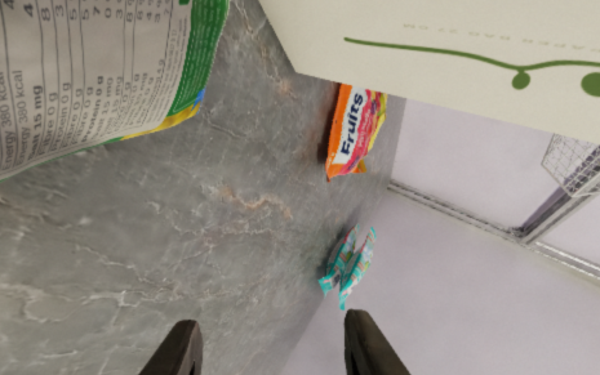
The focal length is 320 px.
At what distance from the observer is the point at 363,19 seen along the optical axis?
17.2cm

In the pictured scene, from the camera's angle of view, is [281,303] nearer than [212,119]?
No

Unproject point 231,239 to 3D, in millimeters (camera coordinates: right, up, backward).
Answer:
(-64, -48, -299)

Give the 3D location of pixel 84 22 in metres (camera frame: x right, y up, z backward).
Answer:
(-0.045, 0.034, -0.065)

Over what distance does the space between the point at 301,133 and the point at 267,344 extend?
0.41 meters

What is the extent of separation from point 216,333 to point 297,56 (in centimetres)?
30.0

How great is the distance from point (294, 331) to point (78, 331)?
1.916 ft

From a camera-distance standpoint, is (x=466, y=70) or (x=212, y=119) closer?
(x=466, y=70)

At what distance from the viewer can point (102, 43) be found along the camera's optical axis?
0.07 metres

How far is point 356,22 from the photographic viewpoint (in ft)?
0.58

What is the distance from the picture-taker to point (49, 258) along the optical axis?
15.4cm

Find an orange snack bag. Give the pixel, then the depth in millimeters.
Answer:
(356,133), 395 millimeters

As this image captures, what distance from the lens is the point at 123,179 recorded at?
6.75 inches

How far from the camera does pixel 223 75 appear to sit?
0.666 ft

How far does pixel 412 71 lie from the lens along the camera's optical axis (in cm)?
19.6

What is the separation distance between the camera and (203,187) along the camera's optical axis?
232 mm

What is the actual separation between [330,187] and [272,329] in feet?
0.87

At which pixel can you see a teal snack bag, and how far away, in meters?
(328,281), 0.644 meters

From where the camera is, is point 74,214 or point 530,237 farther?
point 530,237
